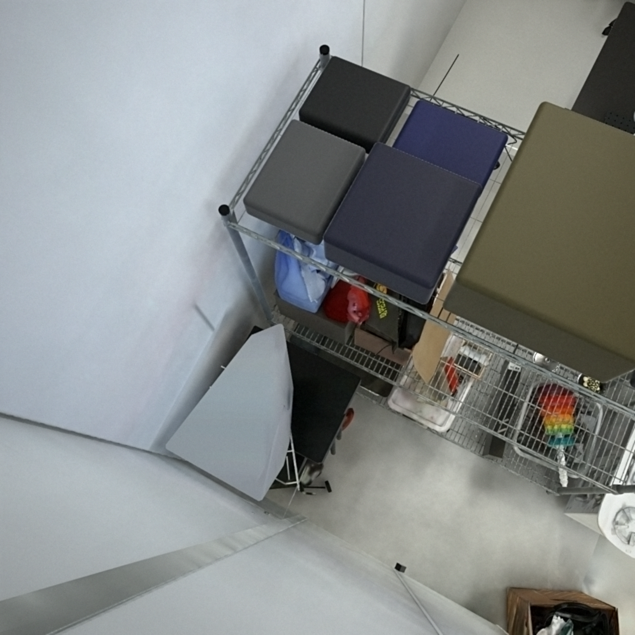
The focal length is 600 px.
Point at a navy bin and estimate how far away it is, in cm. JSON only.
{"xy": [376, 235], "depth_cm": 127.3}
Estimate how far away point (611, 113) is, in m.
2.374
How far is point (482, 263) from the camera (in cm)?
116.9
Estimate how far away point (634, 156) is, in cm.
122.3
